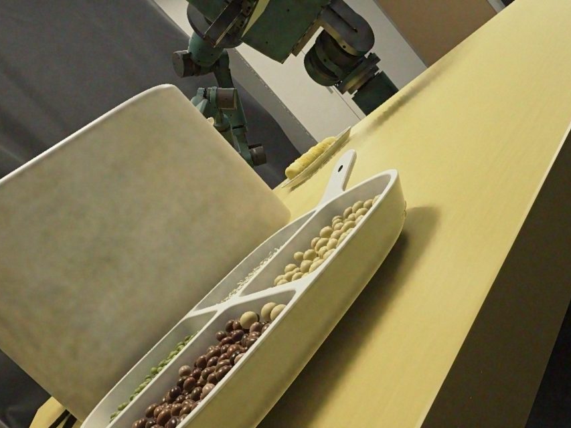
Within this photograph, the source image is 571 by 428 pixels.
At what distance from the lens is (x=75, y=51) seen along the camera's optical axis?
176.4 centimetres

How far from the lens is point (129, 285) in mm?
299

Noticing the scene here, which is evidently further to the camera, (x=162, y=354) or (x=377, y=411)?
(x=162, y=354)

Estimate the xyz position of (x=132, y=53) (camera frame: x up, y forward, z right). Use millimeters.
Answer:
(683, 1893, -648)

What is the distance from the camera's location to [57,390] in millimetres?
281

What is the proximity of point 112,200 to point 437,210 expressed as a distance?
0.23 meters

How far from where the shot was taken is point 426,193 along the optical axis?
0.20 m

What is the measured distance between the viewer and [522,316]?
10.3 cm

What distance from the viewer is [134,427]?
6.38 inches

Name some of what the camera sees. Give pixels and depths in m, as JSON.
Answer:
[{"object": "white plate", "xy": [345, 134], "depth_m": 0.728}, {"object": "white compartment dish", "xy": [252, 353], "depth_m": 0.117}]

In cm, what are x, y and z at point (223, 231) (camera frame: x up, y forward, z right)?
(-1.3, 33.5, -4.7)

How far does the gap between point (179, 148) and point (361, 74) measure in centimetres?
77.4

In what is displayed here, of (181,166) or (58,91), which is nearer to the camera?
(181,166)

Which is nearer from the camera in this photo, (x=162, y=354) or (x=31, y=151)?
(x=162, y=354)

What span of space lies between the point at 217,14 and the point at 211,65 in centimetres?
28.8

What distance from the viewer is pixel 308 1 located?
3.023 ft

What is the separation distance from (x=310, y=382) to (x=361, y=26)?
3.365ft

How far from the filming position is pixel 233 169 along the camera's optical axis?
0.36 m
